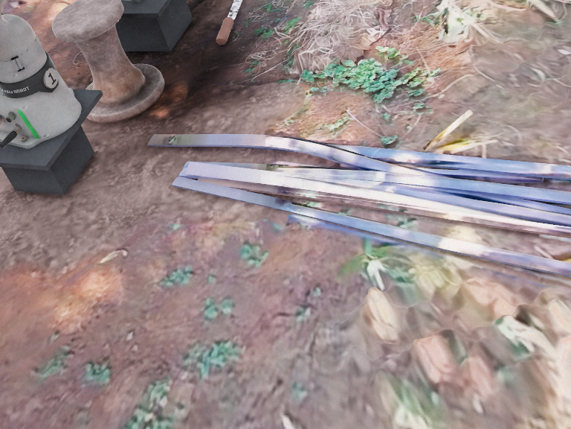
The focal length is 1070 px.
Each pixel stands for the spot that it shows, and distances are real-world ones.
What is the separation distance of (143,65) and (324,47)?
0.47m

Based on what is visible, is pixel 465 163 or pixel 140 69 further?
pixel 140 69

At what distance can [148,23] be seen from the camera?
8.482 feet

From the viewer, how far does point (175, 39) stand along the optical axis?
264.2 cm

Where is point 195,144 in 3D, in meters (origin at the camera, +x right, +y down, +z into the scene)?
(-0.190, -0.148, 2.282)

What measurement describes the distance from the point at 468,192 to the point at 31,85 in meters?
0.89

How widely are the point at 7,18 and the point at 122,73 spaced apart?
1.320 ft

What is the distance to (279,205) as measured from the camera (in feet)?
6.78

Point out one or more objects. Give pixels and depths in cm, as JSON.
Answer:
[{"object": "knife", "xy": [220, 40], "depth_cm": 257.3}, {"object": "low round stool", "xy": [98, 19], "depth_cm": 236.0}, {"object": "long flat strip", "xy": [351, 191], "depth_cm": 201.6}]

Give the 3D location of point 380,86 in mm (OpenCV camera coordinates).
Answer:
(197, -266, 2239)

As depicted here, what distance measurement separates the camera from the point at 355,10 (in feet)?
7.98

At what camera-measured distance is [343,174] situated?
205.8 centimetres

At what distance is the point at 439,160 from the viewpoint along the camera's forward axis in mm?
2013

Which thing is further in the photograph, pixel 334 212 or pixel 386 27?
pixel 386 27

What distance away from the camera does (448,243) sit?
73.24 inches

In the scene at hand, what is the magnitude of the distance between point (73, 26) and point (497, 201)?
103.9 cm

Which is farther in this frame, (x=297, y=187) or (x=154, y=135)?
(x=154, y=135)

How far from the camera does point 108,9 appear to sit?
238.4cm
